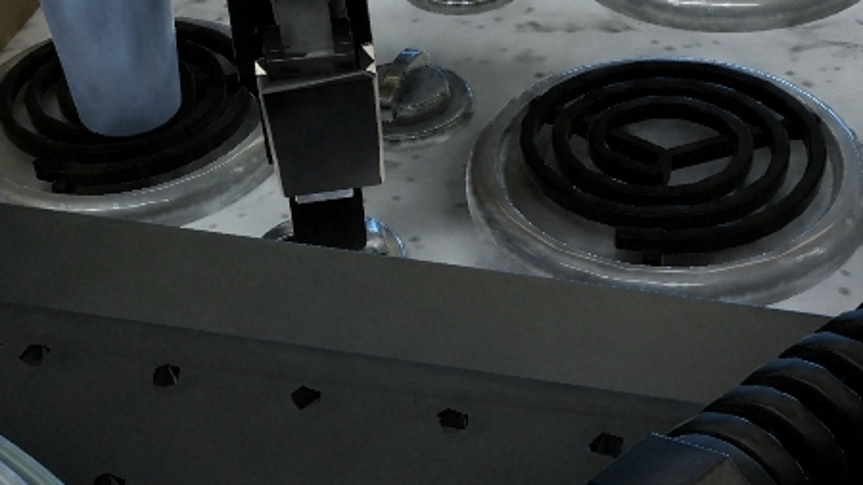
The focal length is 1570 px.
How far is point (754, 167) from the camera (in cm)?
53.1
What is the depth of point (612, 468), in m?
0.21
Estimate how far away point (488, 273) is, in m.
0.30
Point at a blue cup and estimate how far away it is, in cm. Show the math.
Location: (129, 48)
Edges: (49, 33), (174, 21)
Size in pixels = sqrt((174 - 49)^2 + (33 - 21)^2) = 126 px
True size: about 4.3 cm
Depth = focal length * true size / size in pixels = 1570 * 4.3 / 126 = 53.6 cm
